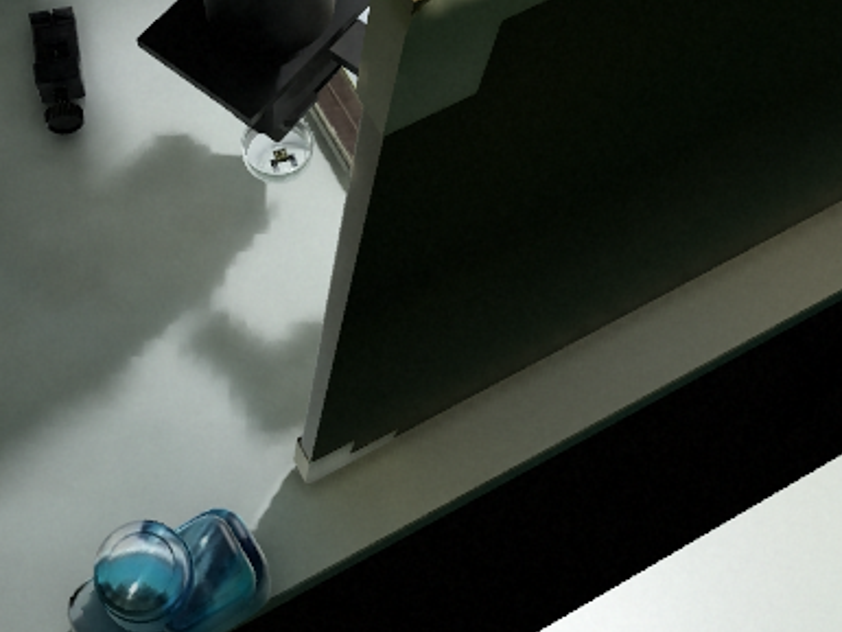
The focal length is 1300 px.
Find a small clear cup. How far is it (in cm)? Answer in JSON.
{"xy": [300, 134], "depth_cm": 68.8}
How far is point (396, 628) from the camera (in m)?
1.278
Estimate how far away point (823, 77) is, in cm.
41.0
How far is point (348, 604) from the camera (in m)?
1.290
